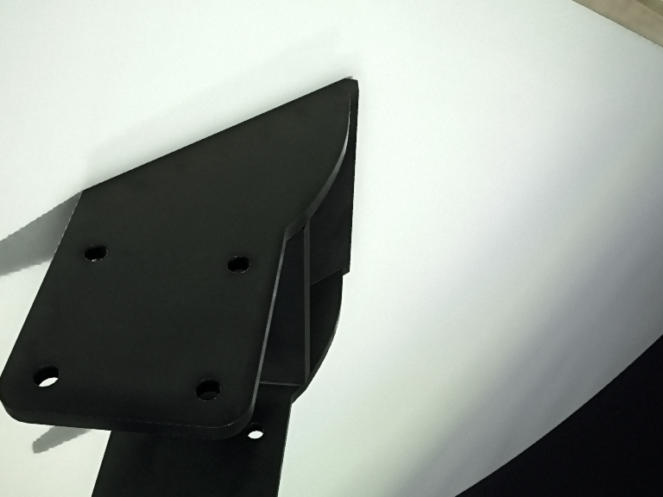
nearest pick (the black angular support near <222, 305>, the spot at <403, 0>): the black angular support near <222, 305>
greater camera distance (the spot at <295, 185>, the spot at <508, 381>): the spot at <508, 381>
greater camera distance (the spot at <639, 160>, the spot at <443, 184>): the spot at <639, 160>
the spot at <266, 229> depth (from camera): 21.7 cm
the spot at <438, 361> ↔ the black angular support near <222, 305> distance: 28.3 cm
depth to the spot at <438, 361>: 46.2 cm
